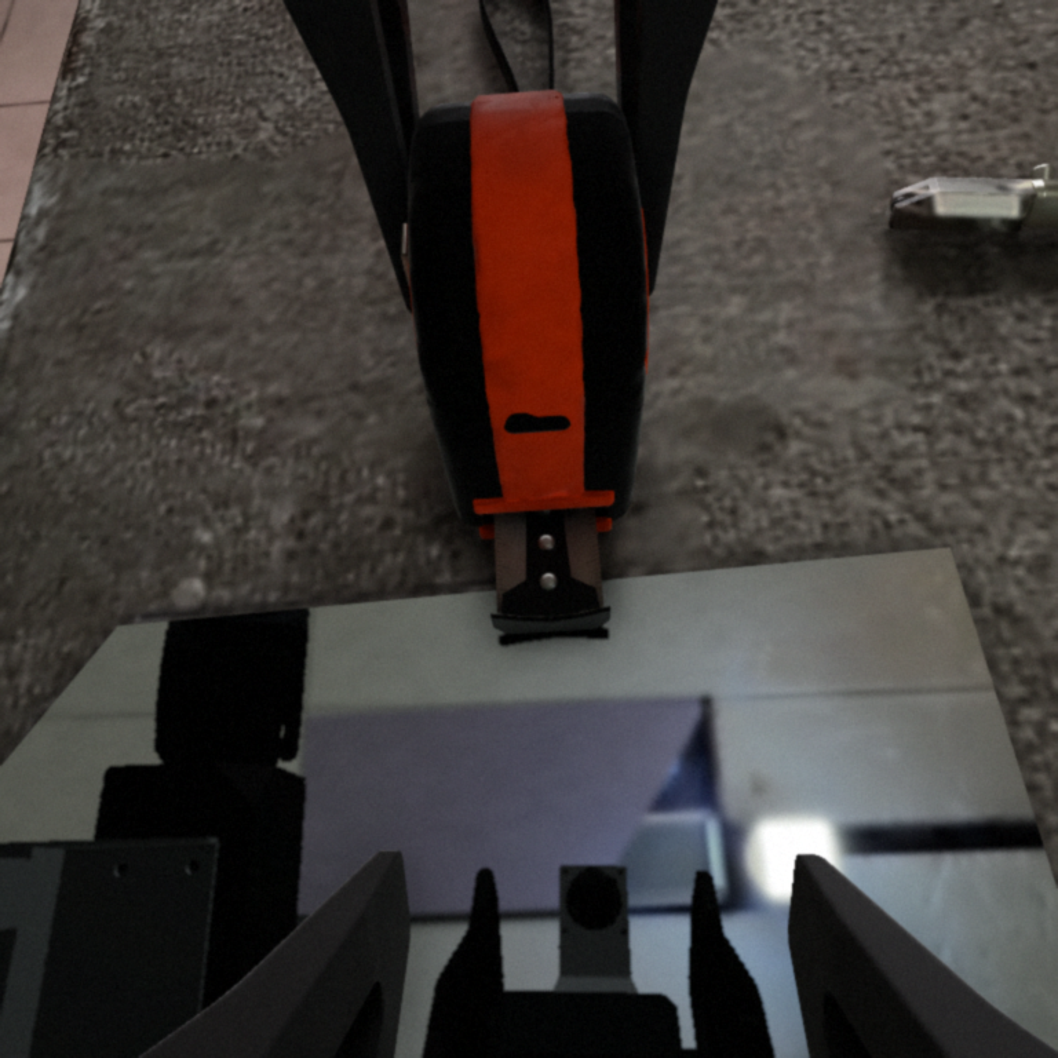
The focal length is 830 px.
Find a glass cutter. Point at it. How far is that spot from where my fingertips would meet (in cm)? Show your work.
Where the fingertips would meet: at (596, 890), depth ≈ 10.5 cm
Glass cutter: at (1033, 211), depth ≈ 19.4 cm
Forward = object depth − fingertip depth = 19.4 − 10.5 = 8.9 cm
Right of the fingertips ≈ 11.0 cm
Down from the fingertips ≈ -12.0 cm
Total distance = √(forward² + right² + down²) = √(8.9² + 11.0² + (-12.0)²) = 18.6 cm
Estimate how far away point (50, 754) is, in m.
0.165
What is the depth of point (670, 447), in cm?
18.7
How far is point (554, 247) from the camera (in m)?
0.126
